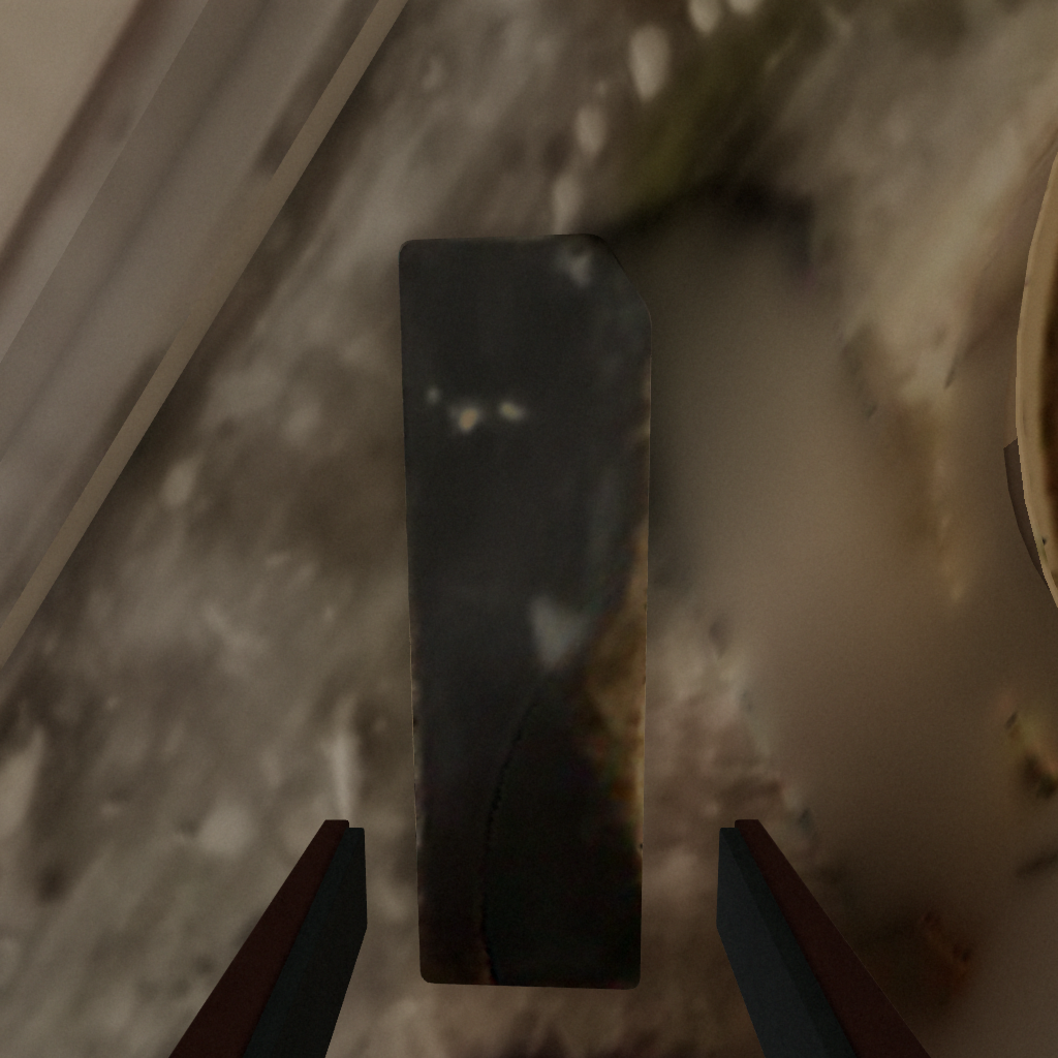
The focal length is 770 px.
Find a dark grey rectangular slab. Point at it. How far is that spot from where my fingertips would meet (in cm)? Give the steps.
Where the fingertips would meet: pixel (541, 856), depth: about 14.2 cm
Dark grey rectangular slab: pixel (549, 858), depth: about 15.7 cm
Forward = object depth - fingertip depth = 15.7 - 14.2 = 1.5 cm
Right of the fingertips: about 0.2 cm
Down from the fingertips: about 0.7 cm
Straight-line distance = sqrt(forward^2 + right^2 + down^2) = sqrt(1.5^2 + 0.2^2 + 0.7^2) = 1.7 cm
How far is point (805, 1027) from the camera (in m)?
0.093
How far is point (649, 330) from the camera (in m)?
0.142
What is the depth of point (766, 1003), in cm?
10.8
